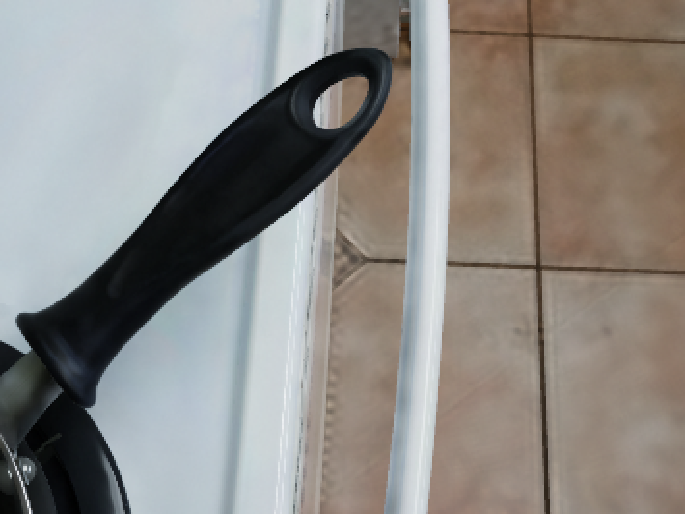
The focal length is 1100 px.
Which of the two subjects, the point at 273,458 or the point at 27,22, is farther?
the point at 27,22

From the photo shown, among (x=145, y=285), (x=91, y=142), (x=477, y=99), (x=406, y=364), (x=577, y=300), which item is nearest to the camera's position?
(x=145, y=285)

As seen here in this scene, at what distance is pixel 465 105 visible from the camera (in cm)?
148.0

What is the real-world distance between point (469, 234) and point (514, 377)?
0.19 m

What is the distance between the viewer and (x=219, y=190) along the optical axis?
327 mm

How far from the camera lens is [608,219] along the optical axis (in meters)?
1.42

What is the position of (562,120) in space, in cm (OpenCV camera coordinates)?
(29.6, -18.3, 147.3)

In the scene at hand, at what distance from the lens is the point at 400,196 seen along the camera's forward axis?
142.4 cm

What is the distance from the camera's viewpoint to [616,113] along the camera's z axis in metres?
1.48

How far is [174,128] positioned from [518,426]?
37.20 inches

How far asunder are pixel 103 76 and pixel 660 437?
40.12 inches

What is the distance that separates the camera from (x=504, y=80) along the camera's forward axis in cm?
149.7

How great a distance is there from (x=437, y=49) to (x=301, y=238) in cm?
15.9

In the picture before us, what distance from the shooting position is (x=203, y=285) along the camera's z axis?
16.05 inches

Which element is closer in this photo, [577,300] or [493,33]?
[577,300]

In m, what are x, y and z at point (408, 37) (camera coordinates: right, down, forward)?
(0.091, -0.305, 1.523)

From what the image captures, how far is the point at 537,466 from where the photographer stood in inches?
50.59

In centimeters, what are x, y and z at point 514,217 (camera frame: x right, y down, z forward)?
(22.1, -5.1, 141.4)

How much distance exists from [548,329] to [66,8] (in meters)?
0.99

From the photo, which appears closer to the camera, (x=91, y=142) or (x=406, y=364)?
(x=91, y=142)

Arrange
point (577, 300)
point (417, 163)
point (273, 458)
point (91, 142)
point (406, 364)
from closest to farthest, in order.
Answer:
point (273, 458) < point (91, 142) < point (406, 364) < point (417, 163) < point (577, 300)

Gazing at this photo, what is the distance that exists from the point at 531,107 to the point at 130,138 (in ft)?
3.65

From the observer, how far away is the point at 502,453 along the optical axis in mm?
1291
